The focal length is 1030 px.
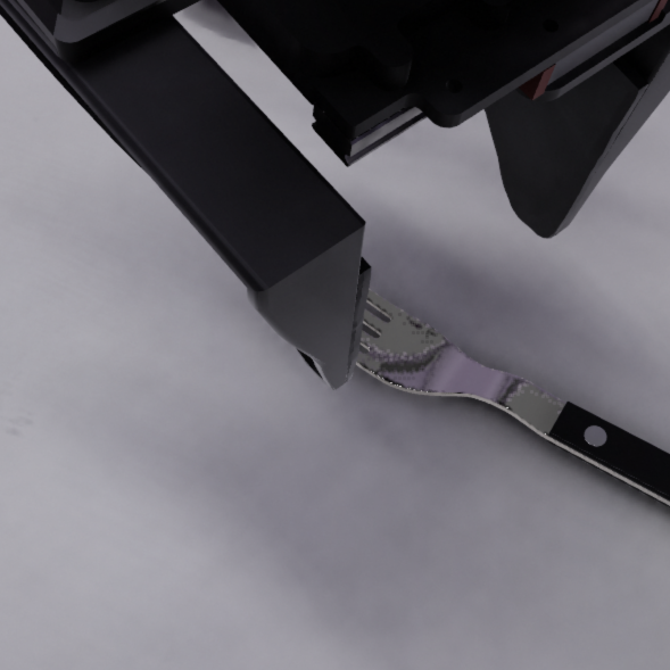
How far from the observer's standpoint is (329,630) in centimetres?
26.8

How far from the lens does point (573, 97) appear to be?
8.36 inches

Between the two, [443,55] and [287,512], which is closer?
[443,55]

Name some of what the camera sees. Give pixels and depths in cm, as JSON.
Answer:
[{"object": "fork", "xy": [440, 373], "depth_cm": 30.3}]

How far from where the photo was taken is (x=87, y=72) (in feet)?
0.545

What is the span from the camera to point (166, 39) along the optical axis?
0.170m

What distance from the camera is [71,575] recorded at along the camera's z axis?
28.0 cm

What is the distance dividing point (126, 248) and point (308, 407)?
0.277ft

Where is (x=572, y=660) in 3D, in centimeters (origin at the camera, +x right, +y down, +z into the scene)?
(6.1, 8.3, 26.1)

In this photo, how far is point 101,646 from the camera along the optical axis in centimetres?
26.9

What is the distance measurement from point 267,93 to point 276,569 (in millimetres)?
177

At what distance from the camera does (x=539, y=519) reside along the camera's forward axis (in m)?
0.282

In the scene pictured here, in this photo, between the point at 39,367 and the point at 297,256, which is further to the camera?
the point at 39,367

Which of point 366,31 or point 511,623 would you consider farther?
point 511,623

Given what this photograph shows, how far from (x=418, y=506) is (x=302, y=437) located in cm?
3.9

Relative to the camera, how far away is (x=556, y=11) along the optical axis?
156mm

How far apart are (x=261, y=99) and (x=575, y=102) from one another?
178 millimetres

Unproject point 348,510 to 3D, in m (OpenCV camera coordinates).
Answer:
(0.004, 0.049, 0.286)
